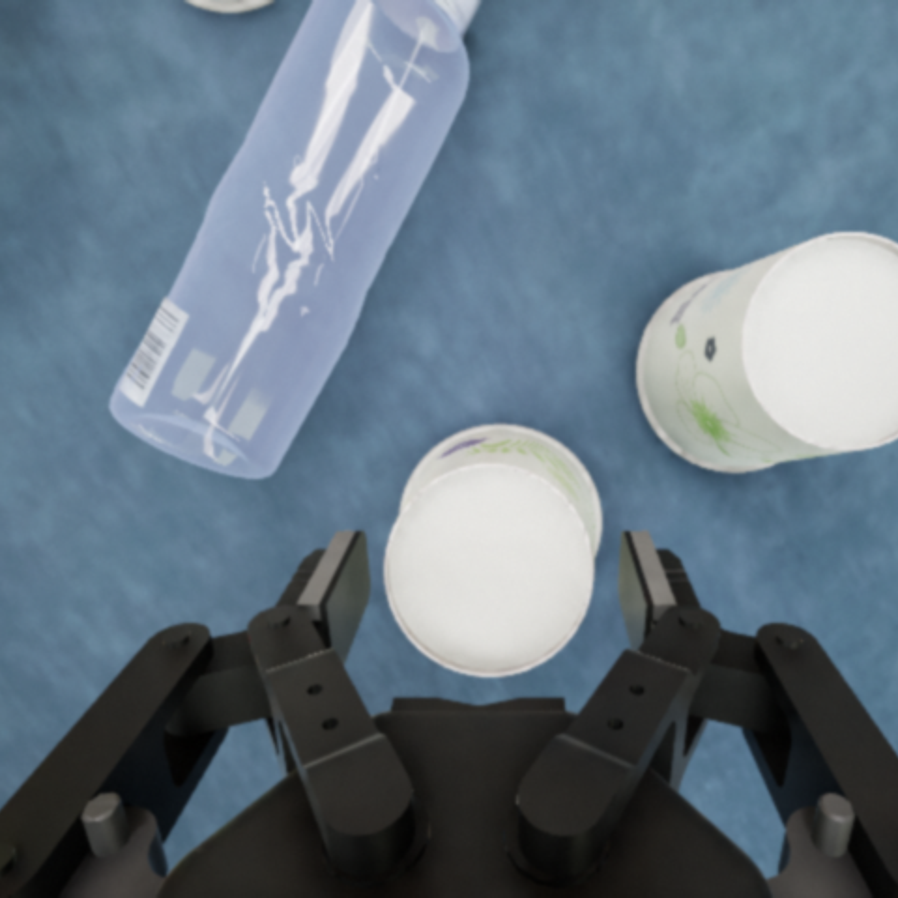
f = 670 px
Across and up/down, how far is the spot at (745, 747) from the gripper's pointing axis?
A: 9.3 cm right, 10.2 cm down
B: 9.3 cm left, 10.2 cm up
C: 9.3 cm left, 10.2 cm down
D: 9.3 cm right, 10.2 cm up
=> A
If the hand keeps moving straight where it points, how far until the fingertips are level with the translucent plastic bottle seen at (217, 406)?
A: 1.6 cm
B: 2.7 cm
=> B
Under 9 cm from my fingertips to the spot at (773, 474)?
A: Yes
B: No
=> B
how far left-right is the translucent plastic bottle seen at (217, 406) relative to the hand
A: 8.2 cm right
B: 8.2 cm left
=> B
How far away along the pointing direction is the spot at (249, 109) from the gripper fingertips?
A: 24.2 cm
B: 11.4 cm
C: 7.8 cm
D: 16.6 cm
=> B
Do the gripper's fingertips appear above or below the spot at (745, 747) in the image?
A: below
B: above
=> B
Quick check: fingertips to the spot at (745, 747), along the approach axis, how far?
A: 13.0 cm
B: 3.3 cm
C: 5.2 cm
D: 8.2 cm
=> B
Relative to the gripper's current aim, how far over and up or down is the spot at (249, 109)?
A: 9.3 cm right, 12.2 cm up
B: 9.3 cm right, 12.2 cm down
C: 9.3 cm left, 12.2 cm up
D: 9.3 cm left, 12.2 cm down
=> C
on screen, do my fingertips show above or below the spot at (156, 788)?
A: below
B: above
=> B
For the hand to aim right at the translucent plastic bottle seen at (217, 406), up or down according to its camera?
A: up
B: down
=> A
